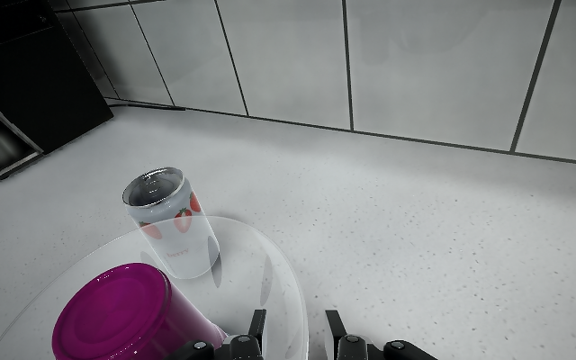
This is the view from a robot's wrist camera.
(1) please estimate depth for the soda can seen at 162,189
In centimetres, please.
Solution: 27.5
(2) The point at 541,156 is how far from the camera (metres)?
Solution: 0.368
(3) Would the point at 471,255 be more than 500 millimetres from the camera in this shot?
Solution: No
